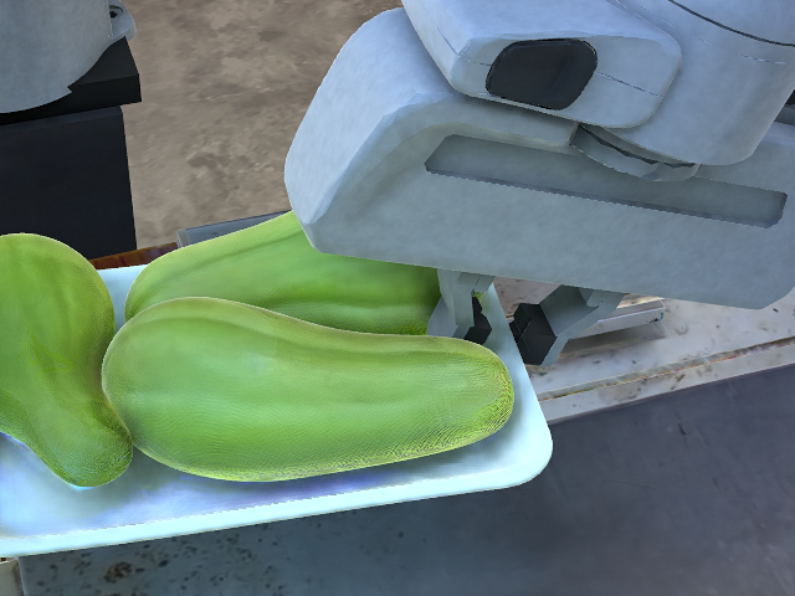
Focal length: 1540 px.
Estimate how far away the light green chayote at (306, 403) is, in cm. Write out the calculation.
Physical size ~ 13.4 cm
Edges: (101, 369), (491, 434)
Size in pixels = sqrt((491 - 101)**2 + (434 - 369)**2) = 395 px
Distance = focal length * physical size / size in pixels = 1540 * 13.4 / 395 = 52.2 cm
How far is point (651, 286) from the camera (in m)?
0.55
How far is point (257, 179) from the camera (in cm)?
228.6
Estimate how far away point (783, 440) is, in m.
0.68
